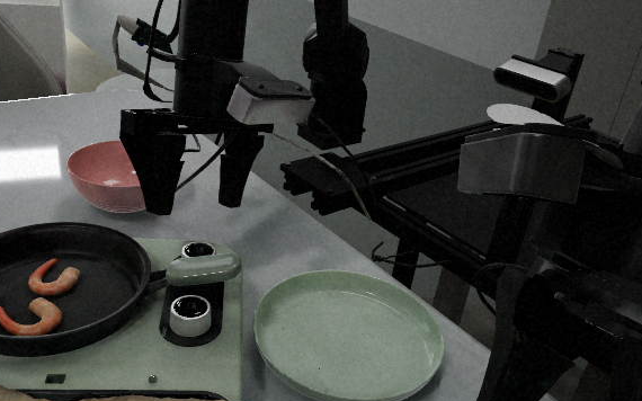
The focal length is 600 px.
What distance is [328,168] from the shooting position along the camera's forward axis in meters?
0.99

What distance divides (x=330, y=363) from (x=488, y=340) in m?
0.65

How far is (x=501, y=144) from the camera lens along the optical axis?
8.93 inches

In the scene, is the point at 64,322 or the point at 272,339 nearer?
the point at 64,322

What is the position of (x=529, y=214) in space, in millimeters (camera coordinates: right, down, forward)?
(282, 19, 821)

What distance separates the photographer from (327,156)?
1.03 metres

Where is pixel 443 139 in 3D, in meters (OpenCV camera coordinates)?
(0.241, -0.121, 1.195)

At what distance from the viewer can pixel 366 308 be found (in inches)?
24.80

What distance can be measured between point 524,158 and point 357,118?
2.678ft

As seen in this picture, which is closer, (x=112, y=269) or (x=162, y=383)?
(x=162, y=383)

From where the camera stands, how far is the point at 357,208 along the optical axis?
1.02m

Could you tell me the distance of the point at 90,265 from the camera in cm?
56.3

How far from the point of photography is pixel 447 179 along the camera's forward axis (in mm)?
1088

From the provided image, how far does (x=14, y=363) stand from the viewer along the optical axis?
434mm

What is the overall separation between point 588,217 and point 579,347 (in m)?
0.10

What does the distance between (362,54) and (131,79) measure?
3.028 feet

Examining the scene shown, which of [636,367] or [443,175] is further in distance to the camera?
[443,175]
